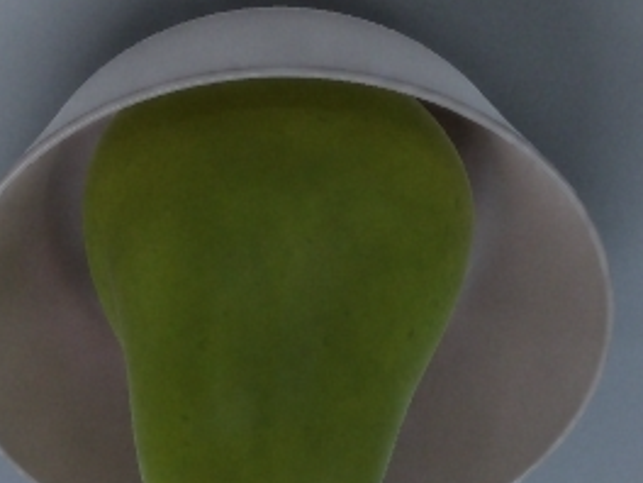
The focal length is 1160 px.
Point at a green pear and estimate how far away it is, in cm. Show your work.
Position in the image: (205, 235)
Endpoints: (129, 397), (450, 317)
Size in the image = sqrt((450 - 129)^2 + (397 - 317)^2) = 331 px
True size ≈ 5.4 cm
Distance from the camera = focal length * true size / size in the image = 1160 * 5.4 / 331 = 18.9 cm
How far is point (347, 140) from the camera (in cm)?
18.0
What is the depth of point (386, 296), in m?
0.177
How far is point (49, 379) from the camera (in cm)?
23.7
